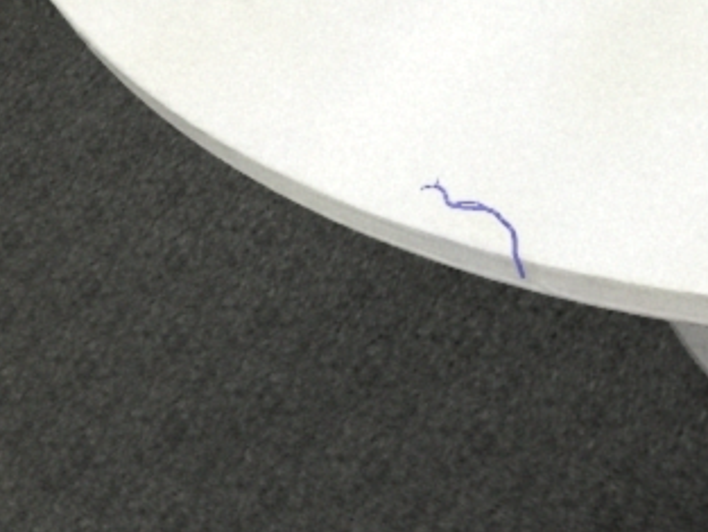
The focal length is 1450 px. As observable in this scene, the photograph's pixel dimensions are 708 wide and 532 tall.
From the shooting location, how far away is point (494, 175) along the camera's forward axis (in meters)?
0.524

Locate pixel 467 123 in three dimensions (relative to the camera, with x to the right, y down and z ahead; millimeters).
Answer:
(42, -53, 542)

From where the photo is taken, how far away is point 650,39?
53.1 cm

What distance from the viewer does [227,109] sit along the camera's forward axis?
59.5 cm

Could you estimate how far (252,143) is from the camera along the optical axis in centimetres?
57.9

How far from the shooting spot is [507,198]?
0.516 meters

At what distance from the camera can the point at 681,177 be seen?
0.492 meters

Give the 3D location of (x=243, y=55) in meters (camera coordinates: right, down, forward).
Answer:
(-0.045, -0.087, 0.609)

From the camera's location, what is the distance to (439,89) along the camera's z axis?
0.557 m

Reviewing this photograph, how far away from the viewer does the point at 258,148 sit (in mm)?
576

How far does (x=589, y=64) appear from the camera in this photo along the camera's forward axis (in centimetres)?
53.6

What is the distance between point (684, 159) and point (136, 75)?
0.248 meters

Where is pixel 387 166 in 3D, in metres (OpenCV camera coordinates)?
(0.013, -0.037, 0.546)
